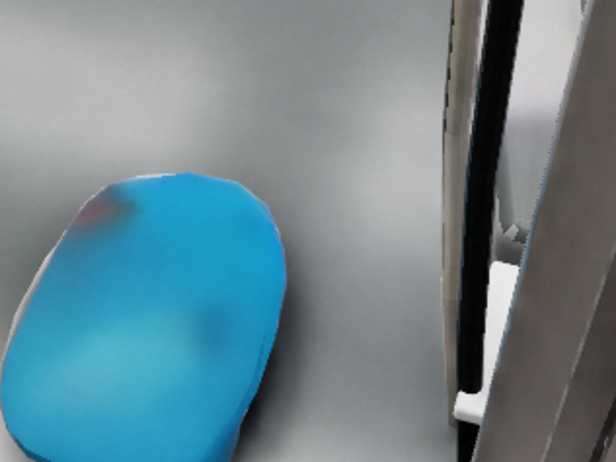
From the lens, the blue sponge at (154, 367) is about 10.2 inches away.
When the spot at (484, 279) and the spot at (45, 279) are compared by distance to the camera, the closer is the spot at (484, 279).
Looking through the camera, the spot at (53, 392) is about 10.2 inches away.
